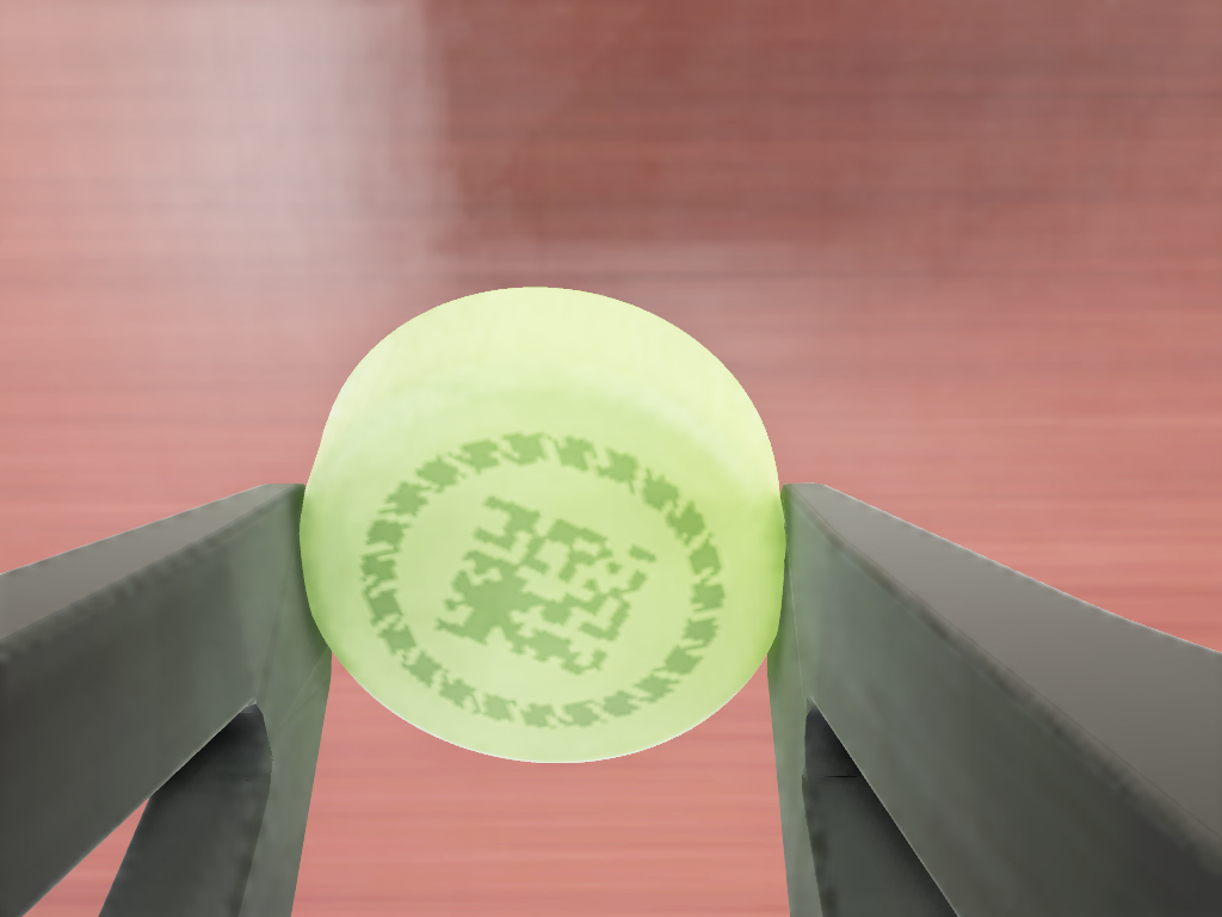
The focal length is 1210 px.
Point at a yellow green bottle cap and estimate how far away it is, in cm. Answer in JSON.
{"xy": [498, 471], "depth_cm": 6.9}
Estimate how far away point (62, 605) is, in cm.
4.4
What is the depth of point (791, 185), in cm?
13.9
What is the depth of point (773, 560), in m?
0.072
